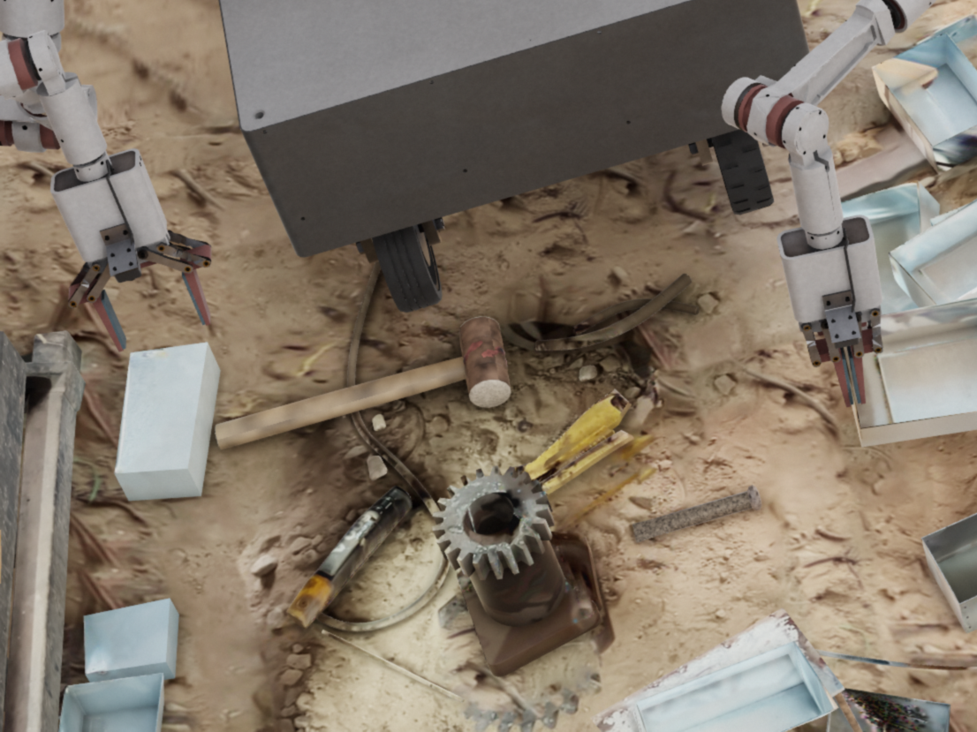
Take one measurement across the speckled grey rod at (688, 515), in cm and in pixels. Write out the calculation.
True span ≈ 13.3 cm
Endpoints: (633, 530), (760, 496)
Span in the image = √((760 - 633)² + (530 - 496)²) = 131 px
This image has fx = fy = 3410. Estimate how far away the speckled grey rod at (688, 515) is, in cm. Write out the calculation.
Distance = focal length × true span / span in the image = 3410 × 13.3 / 131 = 346.2 cm
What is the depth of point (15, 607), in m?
3.382
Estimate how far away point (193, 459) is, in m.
3.551
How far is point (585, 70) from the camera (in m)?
3.346
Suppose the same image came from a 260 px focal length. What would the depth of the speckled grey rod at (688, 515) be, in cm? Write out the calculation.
Distance = focal length × true span / span in the image = 260 × 13.3 / 131 = 26.4 cm
